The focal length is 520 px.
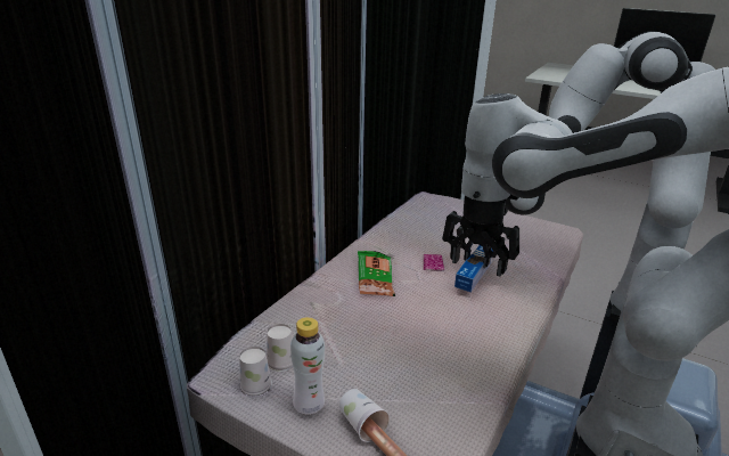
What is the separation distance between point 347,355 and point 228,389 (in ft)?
0.918

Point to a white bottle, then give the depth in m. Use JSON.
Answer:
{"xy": [306, 357], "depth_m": 0.990}

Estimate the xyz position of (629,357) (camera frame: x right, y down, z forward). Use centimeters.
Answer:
(45.6, 22.2, 89.5)

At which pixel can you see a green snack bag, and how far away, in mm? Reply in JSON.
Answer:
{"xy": [375, 270], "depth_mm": 1507}

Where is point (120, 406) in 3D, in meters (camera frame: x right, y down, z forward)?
(-0.481, 0.351, 1.025)

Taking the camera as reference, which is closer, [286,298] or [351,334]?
[351,334]

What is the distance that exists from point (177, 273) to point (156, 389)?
0.281 m

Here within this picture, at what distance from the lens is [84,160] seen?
89.4cm

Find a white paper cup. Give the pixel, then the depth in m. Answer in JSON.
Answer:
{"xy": [357, 407], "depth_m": 1.016}

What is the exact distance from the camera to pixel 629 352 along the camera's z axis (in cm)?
89.8

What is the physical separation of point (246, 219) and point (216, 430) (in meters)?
0.514

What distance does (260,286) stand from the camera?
147.9 centimetres

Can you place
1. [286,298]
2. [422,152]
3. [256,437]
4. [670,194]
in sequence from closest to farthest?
[256,437] → [670,194] → [286,298] → [422,152]

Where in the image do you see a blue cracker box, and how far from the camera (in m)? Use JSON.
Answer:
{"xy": [472, 268], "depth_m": 1.451}

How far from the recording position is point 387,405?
1.098m

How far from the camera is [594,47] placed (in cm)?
116.8

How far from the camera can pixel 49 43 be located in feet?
2.572

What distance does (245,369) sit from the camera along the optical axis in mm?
1085

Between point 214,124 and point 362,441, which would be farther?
point 214,124

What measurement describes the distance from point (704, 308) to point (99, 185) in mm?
1017

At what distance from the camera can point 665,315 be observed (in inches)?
29.90
